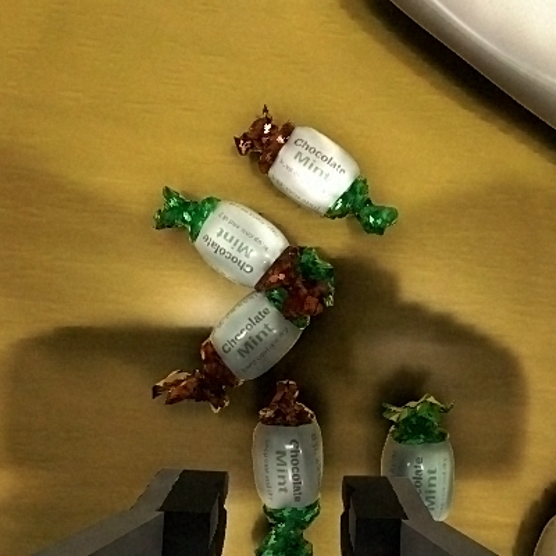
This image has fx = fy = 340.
### Before approaching the wrapped mint @ x=296, y=501, how far must I move horizontally and vertically to be lined up (centimetres)? Tell me briefly.
0.3 cm right and 0.6 cm down in the gripper frame.

### Lateral offset direction of pixel x=34, y=142 relative to the TCP: left or right? Tell me briefly.
Left, judging by the image.

### Calculate the tool-frame translation, excluding approach, that aligns the gripper with pixel x=271, y=323. (in centimetres) Tell me briefly.
0.4 cm left and 4.0 cm up in the gripper frame.

### How far is it, along the gripper's heading, from the fingertips to the wrapped mint @ x=296, y=501 (centimetres)? Tell me briefly.
Roughly 0.9 cm.

### Determine the axial distance between the fingertips and pixel x=34, y=142. (in centimetres) Tell me briefly.
About 2.2 cm along the axis.

### How much more must the gripper move forward for its fingers to be level with pixel x=271, y=323 (centimetres)? Tell me briefly.
Close to 0.8 cm.

